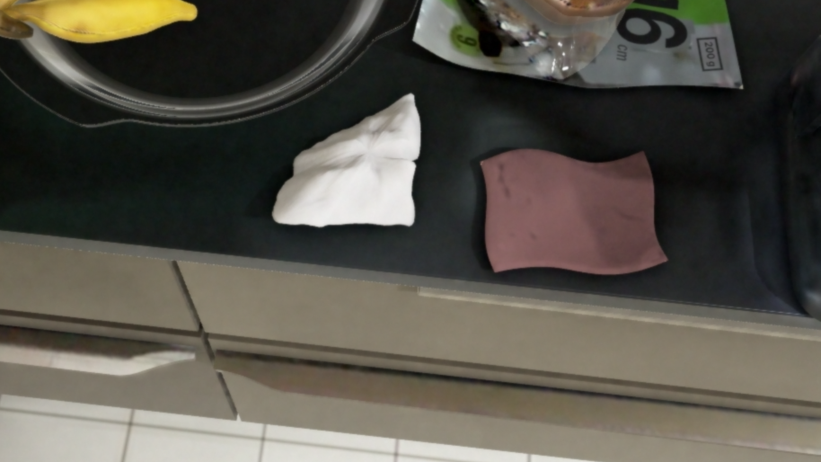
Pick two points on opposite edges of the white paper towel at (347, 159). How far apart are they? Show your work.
Actual size ≈ 8.2 cm
Edges: (294, 159), (414, 159)
Size in pixels = 414 - 294 = 120 px
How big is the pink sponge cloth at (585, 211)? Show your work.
Actual size ≈ 11.4 cm
Edges: (486, 211), (653, 211)
Size in pixels = 653 - 486 = 167 px
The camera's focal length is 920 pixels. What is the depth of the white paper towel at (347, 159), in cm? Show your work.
Distance from the camera = focal length · actual size / size in pixels = 920 · 8.2 / 120 = 62.9 cm
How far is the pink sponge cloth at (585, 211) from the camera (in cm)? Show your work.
Distance from the camera = focal length · actual size / size in pixels = 920 · 11.4 / 167 = 62.8 cm
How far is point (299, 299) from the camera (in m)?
0.737
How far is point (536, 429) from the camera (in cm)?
111.8
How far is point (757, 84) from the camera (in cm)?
67.8
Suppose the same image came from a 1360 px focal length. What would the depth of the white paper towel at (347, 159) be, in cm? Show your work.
Distance from the camera = focal length · actual size / size in pixels = 1360 · 8.2 / 120 = 92.9 cm
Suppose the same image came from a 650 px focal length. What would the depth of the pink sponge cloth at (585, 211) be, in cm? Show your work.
Distance from the camera = focal length · actual size / size in pixels = 650 · 11.4 / 167 = 44.4 cm
